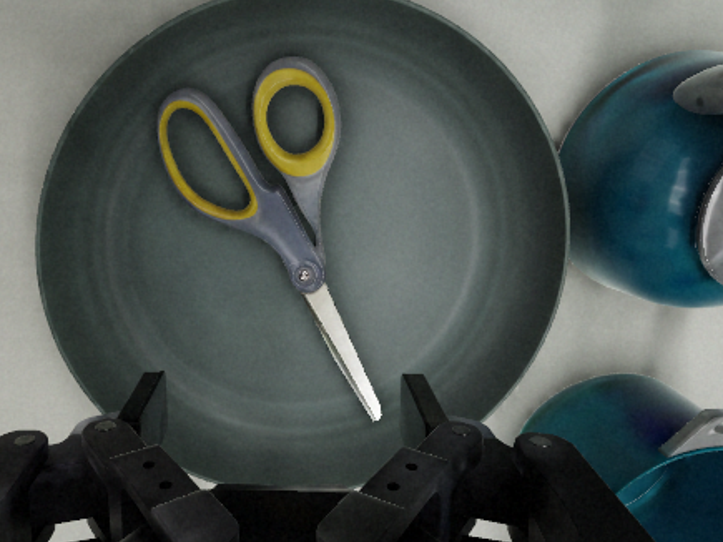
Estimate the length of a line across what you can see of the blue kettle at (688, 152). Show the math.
Real size: about 12.1 cm
Edges: (688, 50), (688, 307)
Size in the image = 307 - 50 = 257 px
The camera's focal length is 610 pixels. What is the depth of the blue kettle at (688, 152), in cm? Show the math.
Depth = focal length * real size / size in the image = 610 * 12.1 / 257 = 28.7 cm
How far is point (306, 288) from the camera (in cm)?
31.0
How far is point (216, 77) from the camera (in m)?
0.289
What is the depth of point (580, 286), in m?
0.339
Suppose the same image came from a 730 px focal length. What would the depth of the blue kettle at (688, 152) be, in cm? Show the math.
Depth = focal length * real size / size in the image = 730 * 12.1 / 257 = 34.4 cm
